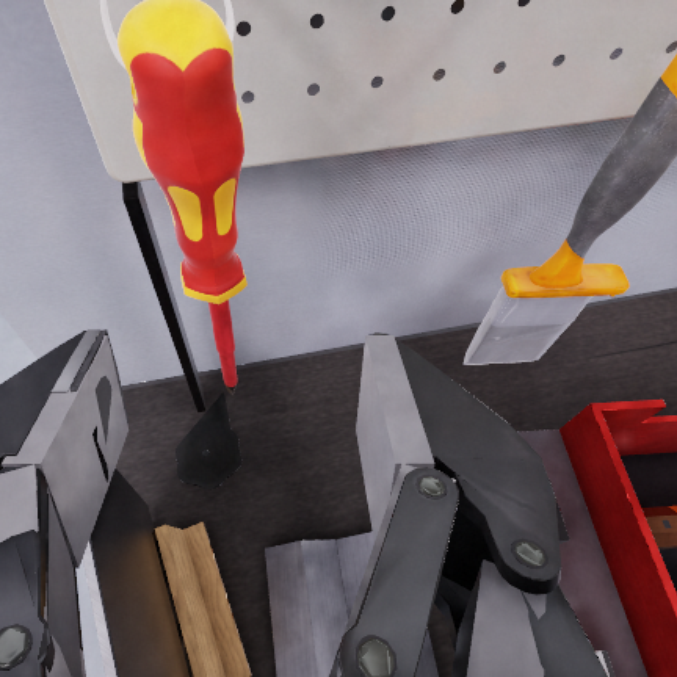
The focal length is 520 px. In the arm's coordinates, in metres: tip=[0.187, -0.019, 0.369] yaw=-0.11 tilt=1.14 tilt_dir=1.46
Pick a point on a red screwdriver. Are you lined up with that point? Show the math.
Red screwdriver: pixel (184, 144)
Spot straight below the gripper: (269, 573)
Offset right in the picture: about -0.015 m
Offset up in the picture: about 0.056 m
Picture right, in the arm's axes = (cos(yaw), sin(yaw)) = (cos(-0.11), sin(-0.11)) = (0.994, -0.110)
Picture up, in the arm's axes = (-sin(yaw), cos(yaw)) = (0.110, 0.994)
Move = offset right * picture right + offset up * picture up = -0.015 * (0.994, -0.110) + 0.056 * (0.110, 0.994) = (-0.009, 0.057) m
Goal = tip + move = (0.187, -0.019) + (-0.009, 0.057) = (0.178, 0.038) m
Distance to move = sqrt((-0.009)^2 + 0.057^2) = 0.058 m
Lined up (within 0.02 m)? 0.058 >= 0.02, so no
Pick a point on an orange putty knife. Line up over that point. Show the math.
Orange putty knife: pixel (527, 336)
Spot straight below the gripper: (269, 573)
Offset right in the picture: about 0.154 m
Offset up in the picture: about 0.107 m
Picture right, in the arm's axes = (cos(yaw), sin(yaw)) = (cos(-0.11), sin(-0.11)) = (0.994, -0.110)
Picture up, in the arm's axes = (-sin(yaw), cos(yaw)) = (0.110, 0.994)
Move = offset right * picture right + offset up * picture up = 0.154 * (0.994, -0.110) + 0.107 * (0.110, 0.994) = (0.165, 0.089) m
Goal = tip + move = (0.187, -0.019) + (0.165, 0.089) = (0.352, 0.070) m
Distance to move = sqrt(0.165^2 + 0.089^2) = 0.187 m
Lined up to begin with (within 0.02 m)? 0.187 >= 0.02, so no
